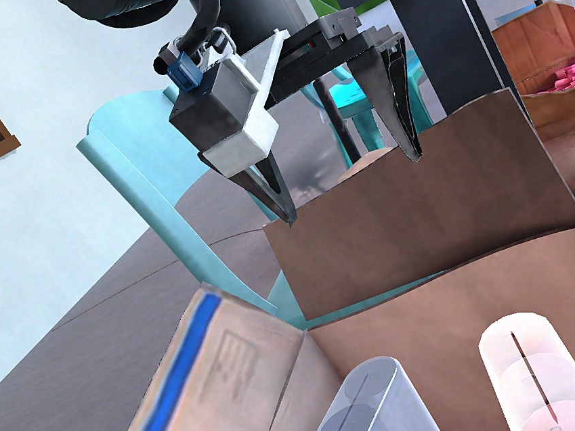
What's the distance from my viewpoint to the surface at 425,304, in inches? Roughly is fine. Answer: 20 in
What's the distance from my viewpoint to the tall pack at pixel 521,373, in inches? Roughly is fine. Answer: 16 in
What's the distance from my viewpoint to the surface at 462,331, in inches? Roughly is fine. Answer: 21 in
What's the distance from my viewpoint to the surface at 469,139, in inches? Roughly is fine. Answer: 20 in
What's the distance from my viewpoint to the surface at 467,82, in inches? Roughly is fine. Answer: 22 in
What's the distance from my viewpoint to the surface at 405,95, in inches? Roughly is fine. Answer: 15 in
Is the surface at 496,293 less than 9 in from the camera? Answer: no
